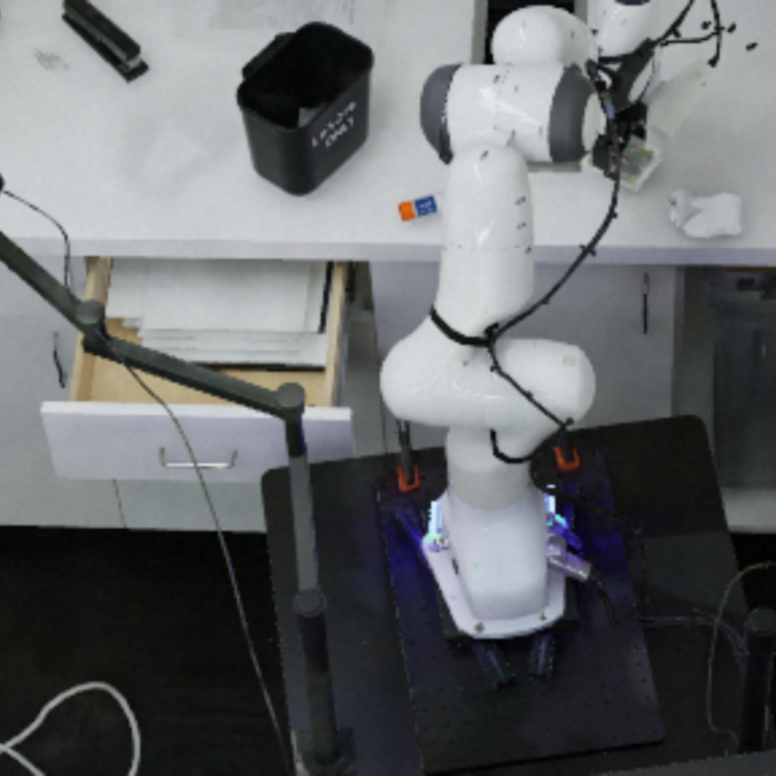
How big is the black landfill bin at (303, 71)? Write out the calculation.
Real size ≈ 24.2 cm
Edge pixels: (297, 196), (308, 22)
Size in pixels = √((308 − 297)² + (196 − 22)²) = 174 px
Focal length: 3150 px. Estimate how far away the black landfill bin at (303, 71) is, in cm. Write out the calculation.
Depth = focal length × real size ÷ size in pixels = 3150 × 24.2 ÷ 174 = 438.1 cm
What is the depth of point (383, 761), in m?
3.94
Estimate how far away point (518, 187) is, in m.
3.66
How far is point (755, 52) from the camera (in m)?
4.51
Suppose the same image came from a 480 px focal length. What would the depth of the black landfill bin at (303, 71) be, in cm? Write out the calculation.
Depth = focal length × real size ÷ size in pixels = 480 × 24.2 ÷ 174 = 66.8 cm
